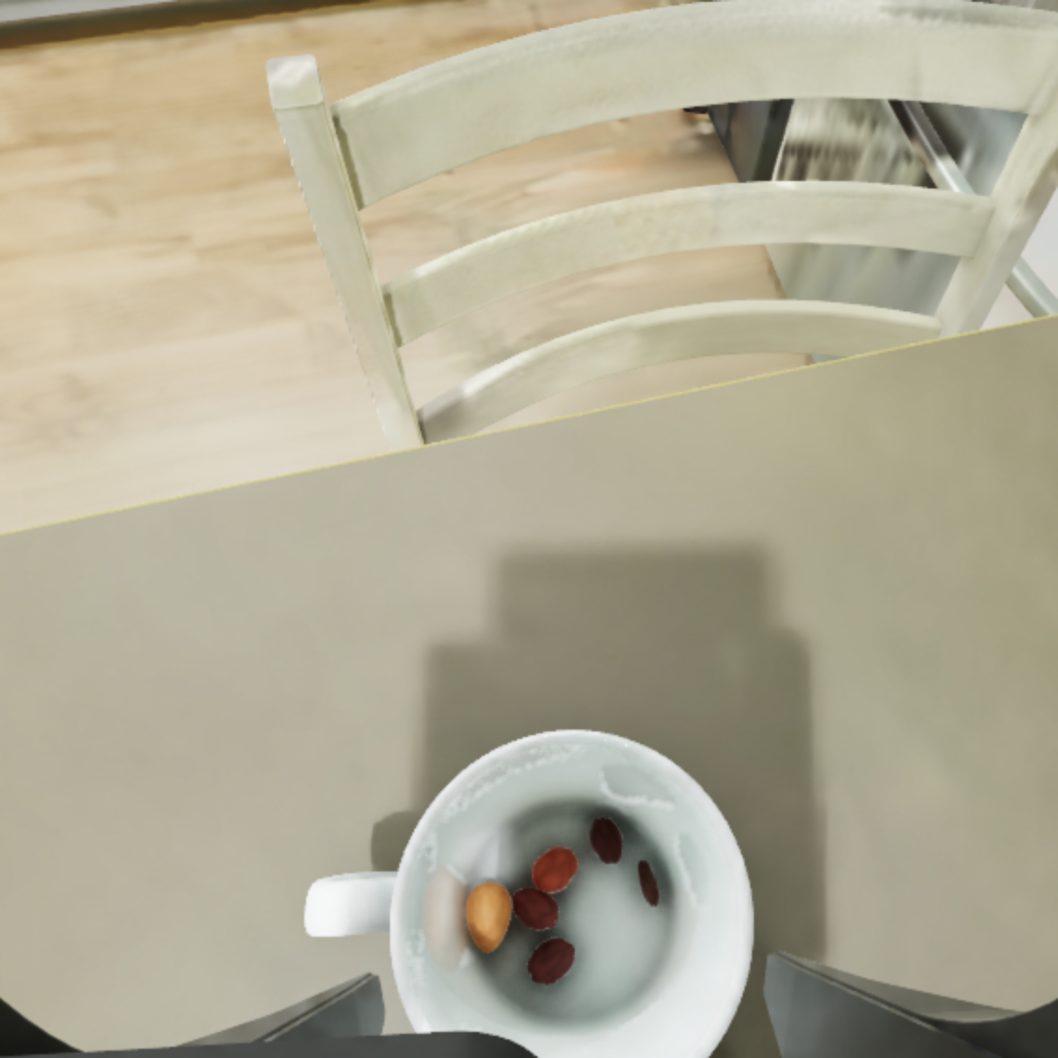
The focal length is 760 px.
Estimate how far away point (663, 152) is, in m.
1.662
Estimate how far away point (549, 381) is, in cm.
57.2
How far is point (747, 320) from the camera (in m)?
0.581
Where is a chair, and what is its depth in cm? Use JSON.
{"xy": [1040, 51], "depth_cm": 42.1}
